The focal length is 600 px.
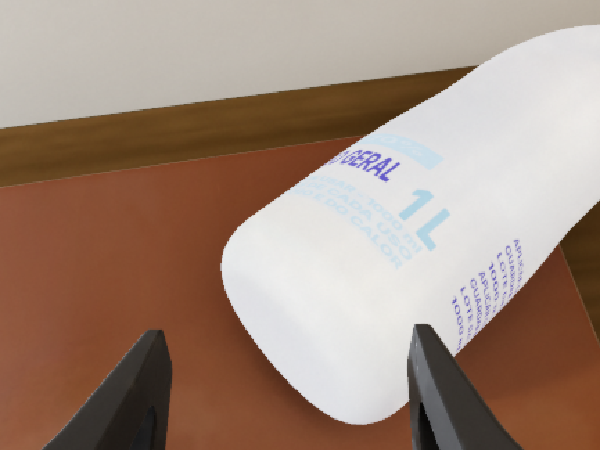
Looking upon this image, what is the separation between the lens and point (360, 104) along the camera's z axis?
1.120 ft

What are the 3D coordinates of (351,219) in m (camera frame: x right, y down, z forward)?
(0.016, -0.001, 0.182)

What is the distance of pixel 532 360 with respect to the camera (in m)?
0.24

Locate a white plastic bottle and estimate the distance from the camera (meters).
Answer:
[372, 213], 0.184 meters

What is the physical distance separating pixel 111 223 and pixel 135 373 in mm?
213

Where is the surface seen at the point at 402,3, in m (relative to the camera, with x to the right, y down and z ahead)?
(0.059, -0.126, 0.351)

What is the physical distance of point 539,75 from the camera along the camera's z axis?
22.5 cm

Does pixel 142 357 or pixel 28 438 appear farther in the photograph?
pixel 28 438

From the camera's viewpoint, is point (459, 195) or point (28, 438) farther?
point (28, 438)

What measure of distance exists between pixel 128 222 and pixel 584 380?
0.724 feet

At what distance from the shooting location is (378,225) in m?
0.18

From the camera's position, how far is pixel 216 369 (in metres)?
0.25

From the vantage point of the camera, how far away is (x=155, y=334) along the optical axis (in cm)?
11.7

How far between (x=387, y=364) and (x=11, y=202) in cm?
23.6

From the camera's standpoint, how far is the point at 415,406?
114 millimetres

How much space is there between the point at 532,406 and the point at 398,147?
114 millimetres

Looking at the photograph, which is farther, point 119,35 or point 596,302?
point 119,35

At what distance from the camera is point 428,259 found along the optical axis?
0.593ft
